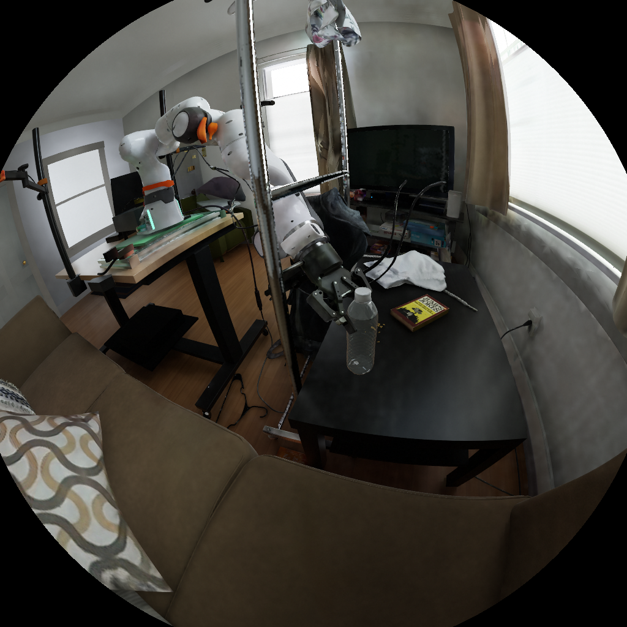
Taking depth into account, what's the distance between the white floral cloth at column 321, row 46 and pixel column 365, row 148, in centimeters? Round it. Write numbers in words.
one hundred forty-one centimetres

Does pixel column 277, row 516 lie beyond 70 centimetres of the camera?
nope

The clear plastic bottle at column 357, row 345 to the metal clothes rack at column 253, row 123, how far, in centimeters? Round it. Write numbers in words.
forty-one centimetres

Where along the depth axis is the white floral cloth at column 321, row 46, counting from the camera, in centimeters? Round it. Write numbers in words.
forty-two centimetres

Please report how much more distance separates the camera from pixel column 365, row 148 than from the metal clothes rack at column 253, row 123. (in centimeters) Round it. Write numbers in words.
one hundred forty-four centimetres

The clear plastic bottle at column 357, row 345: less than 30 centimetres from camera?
nope

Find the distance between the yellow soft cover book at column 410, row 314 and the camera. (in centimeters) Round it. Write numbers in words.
sixty-nine centimetres

